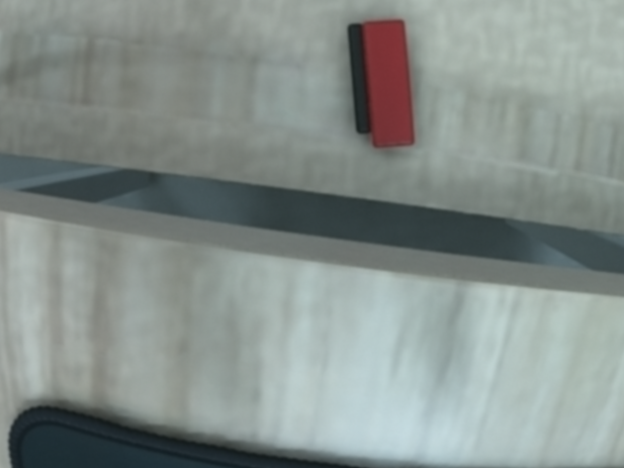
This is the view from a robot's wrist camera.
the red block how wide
1.5cm.
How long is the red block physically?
3.4cm.
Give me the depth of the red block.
13.4cm.
